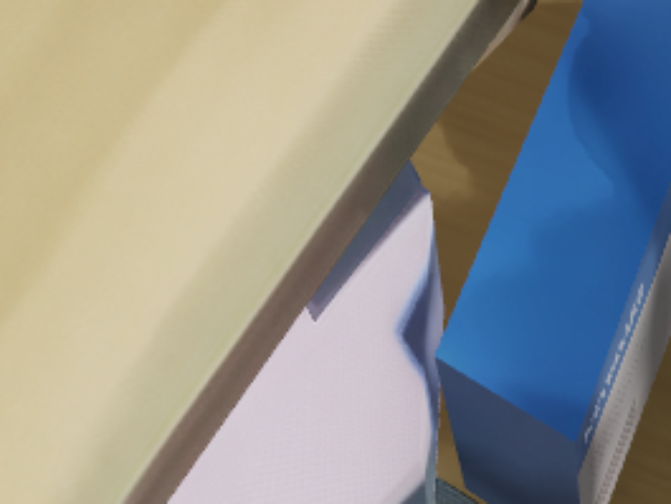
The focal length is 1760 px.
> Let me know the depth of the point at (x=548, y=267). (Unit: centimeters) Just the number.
51.5
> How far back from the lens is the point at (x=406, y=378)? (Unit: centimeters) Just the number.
52.7
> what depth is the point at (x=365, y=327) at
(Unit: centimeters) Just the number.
53.4
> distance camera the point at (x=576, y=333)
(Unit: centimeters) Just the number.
50.0
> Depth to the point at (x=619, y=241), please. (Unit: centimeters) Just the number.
51.7
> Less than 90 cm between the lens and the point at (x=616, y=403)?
Yes.
